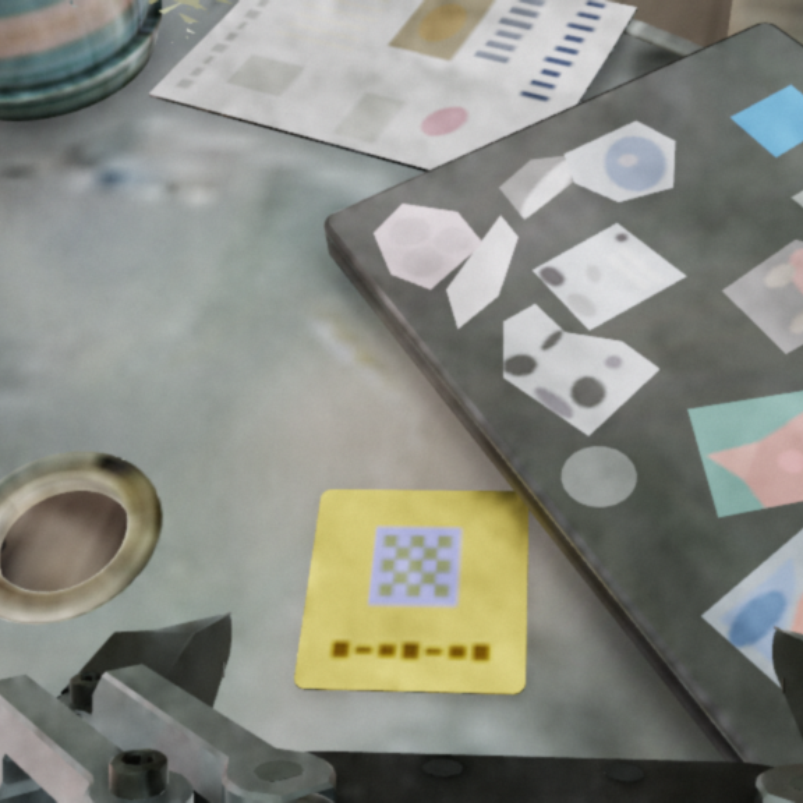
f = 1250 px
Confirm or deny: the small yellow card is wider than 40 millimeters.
yes
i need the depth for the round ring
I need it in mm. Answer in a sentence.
In this image, the depth of the round ring is roughly 482 millimeters.
